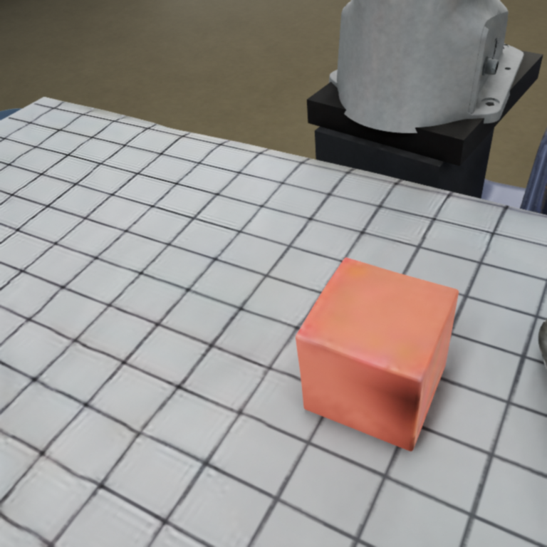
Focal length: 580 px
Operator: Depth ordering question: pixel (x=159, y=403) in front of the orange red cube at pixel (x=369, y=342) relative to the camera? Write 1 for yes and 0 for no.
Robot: 0
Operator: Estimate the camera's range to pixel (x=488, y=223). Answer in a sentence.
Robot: Its depth is about 47.2 cm.
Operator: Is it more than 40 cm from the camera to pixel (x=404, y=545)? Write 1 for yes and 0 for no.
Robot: 0
